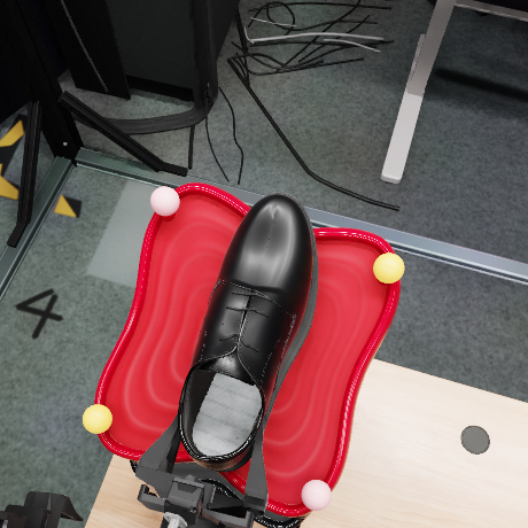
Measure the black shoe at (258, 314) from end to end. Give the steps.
True size ≈ 27.1 cm
Opposite edges: (204, 467), (299, 202)
Apparent size = √((299 − 204)² + (467 − 202)²) = 282 px
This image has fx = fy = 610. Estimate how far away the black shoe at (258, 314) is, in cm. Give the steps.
Distance from the camera = focal length × true size / apparent size = 610 × 27.1 / 282 = 58.6 cm
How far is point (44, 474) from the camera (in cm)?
165.1
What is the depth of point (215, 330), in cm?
56.1
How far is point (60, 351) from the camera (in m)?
1.780
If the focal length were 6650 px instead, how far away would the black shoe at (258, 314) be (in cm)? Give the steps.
Distance from the camera = focal length × true size / apparent size = 6650 × 27.1 / 282 = 639.1 cm
